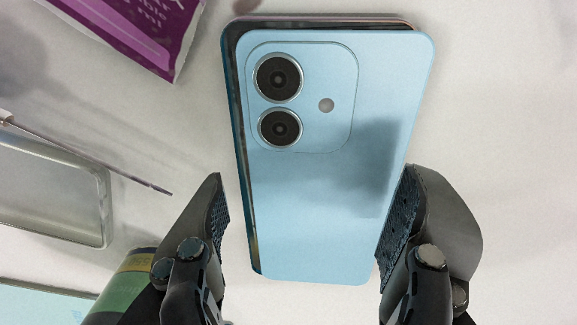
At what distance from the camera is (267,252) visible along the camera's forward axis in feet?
0.579

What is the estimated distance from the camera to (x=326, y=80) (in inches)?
4.20

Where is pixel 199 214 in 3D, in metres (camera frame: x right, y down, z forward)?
(-0.034, 0.020, 0.104)

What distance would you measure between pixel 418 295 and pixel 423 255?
0.038 ft

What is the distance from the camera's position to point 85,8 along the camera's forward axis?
0.096m

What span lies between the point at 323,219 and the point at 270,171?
0.142 feet

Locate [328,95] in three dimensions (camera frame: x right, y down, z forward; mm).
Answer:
(16, -27, 110)

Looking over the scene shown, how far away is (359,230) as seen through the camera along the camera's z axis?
6.19 inches

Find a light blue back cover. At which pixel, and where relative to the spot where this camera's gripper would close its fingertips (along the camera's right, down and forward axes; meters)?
(299,101), offset (-0.005, -0.032, -0.021)

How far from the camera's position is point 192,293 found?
0.068 meters

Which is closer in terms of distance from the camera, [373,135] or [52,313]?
[373,135]

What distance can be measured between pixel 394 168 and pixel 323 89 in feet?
0.175

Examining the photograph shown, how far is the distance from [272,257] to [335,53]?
13.3 cm

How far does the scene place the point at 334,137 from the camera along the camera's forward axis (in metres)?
0.121

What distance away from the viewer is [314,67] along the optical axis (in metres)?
0.104

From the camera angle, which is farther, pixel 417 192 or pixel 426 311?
pixel 417 192

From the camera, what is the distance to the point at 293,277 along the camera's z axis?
0.191m

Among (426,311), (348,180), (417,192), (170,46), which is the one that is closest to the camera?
(426,311)
